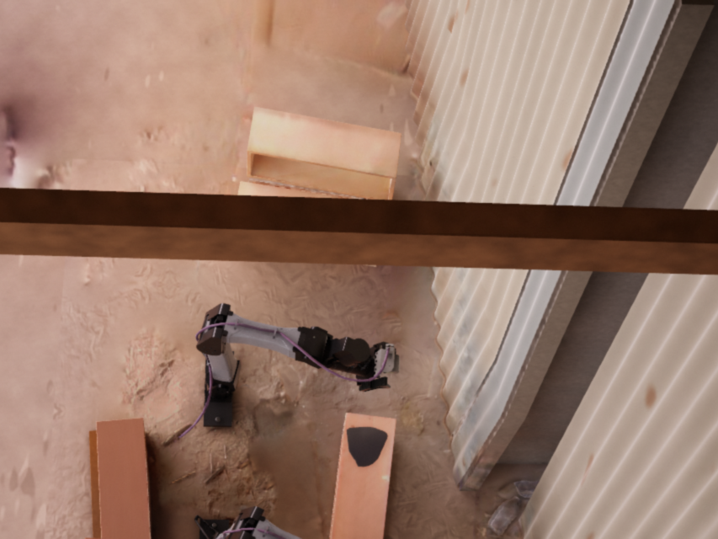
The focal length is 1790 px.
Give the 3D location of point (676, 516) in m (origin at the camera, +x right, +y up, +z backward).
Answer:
(0.533, -0.415, -2.996)

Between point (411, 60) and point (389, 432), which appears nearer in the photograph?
point (389, 432)

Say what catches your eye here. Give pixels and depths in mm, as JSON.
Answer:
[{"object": "plastic bottle", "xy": [511, 509], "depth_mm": 4575}, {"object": "open wooden box", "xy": [374, 153], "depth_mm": 4682}]

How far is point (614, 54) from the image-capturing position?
289.8 centimetres

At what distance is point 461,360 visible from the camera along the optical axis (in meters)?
4.50

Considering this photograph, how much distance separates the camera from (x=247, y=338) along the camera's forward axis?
425.1cm

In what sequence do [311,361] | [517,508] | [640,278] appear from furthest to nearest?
1. [517,508]
2. [311,361]
3. [640,278]

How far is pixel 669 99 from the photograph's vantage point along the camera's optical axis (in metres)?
2.78

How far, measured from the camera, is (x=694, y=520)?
2.85m

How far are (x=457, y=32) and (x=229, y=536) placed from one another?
1.38 m

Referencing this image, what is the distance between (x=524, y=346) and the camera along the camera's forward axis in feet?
12.40

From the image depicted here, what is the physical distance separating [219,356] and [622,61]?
1.81 meters

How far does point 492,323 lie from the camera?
4.21 meters

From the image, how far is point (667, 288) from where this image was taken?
3.05 metres

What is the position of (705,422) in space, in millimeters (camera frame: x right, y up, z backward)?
(547, -241, -2814)

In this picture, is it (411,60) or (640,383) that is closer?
(640,383)

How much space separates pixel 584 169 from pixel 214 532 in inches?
69.01

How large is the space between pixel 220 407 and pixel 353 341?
0.58 meters
